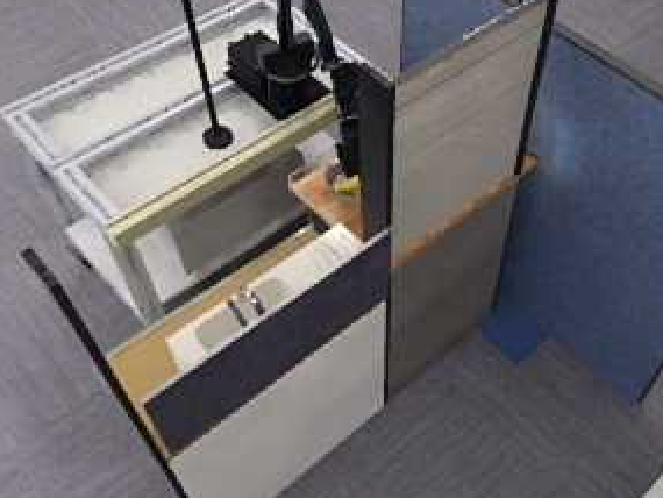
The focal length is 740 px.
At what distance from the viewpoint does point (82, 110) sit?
1.621m

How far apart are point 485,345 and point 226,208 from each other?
69.4 centimetres

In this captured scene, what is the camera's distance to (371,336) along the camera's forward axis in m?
1.406

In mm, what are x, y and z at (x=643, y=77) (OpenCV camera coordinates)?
(512, -280, 1160)

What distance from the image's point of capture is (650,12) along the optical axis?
257.8 cm

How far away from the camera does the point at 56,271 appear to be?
1987 millimetres

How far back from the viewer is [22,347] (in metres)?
1.851

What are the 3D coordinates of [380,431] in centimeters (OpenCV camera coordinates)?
(11.6, 41.3, 165.9)

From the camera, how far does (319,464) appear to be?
1.622 m

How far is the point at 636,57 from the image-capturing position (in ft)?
7.968

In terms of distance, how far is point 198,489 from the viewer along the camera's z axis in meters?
1.318

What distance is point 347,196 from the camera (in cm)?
135.0

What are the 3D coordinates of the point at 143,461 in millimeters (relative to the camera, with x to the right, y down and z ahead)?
(-398, 462, 1655)

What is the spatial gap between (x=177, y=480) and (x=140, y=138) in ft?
2.238
